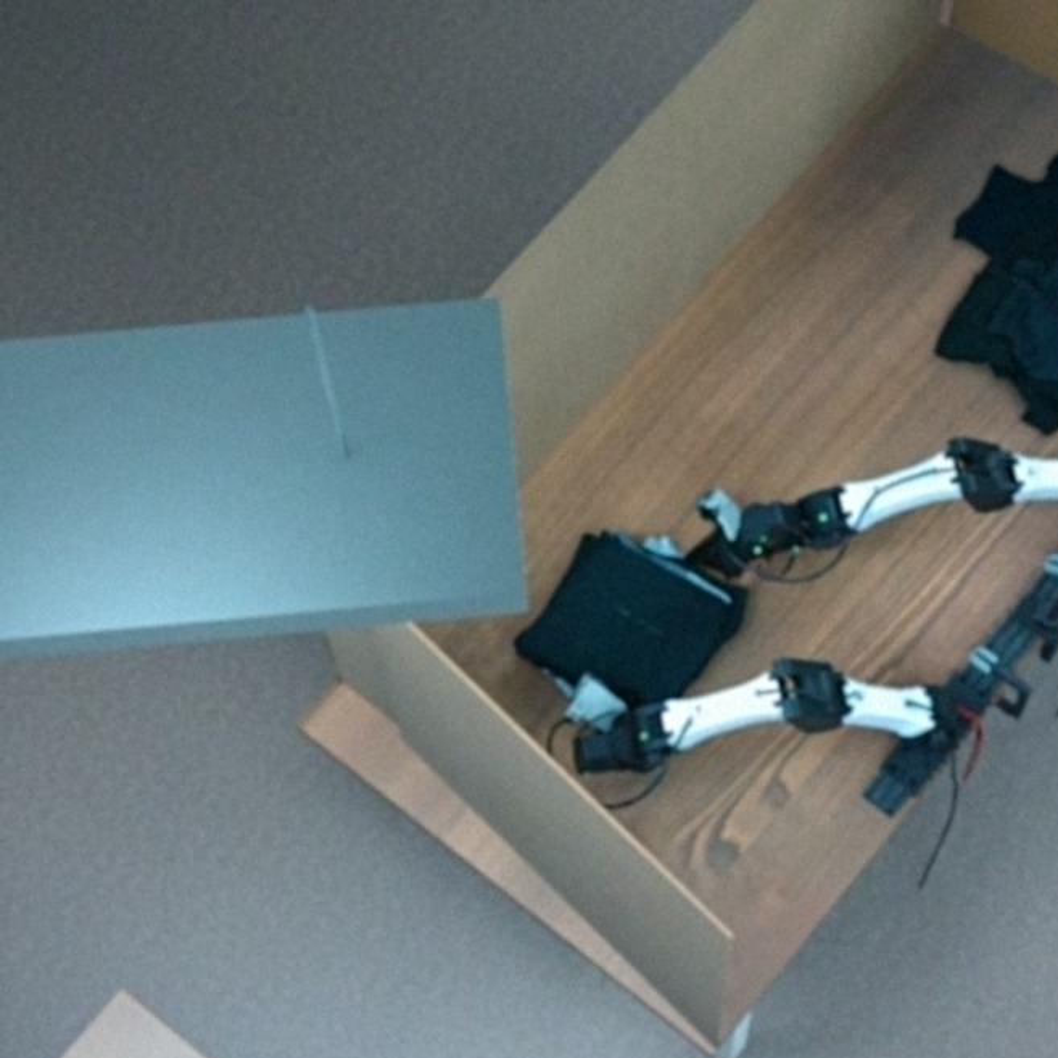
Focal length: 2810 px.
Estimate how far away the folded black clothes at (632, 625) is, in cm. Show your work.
True size ≈ 27.1 cm
Edges: (554, 589), (710, 661)
Apparent size = √((710 − 554)² + (661 − 589)²) = 172 px
Depth = focal length × true size / apparent size = 2810 × 27.1 / 172 = 442.7 cm
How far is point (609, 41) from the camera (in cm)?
570.7
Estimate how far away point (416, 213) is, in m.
5.580
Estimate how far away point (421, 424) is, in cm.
244.2
